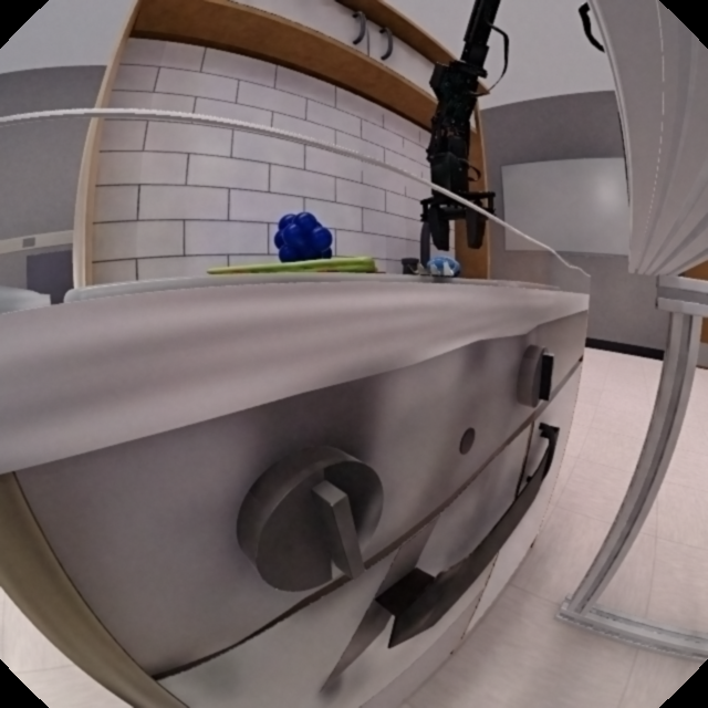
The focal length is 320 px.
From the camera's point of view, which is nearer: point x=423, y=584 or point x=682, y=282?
point x=423, y=584
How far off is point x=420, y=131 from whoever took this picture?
19.0 inches
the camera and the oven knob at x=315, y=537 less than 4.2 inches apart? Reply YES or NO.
YES
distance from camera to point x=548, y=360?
7.2 inches
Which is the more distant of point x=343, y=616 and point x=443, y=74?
point x=443, y=74
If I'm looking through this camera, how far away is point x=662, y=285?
9.1 inches
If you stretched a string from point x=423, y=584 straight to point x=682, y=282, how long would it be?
15.1 inches
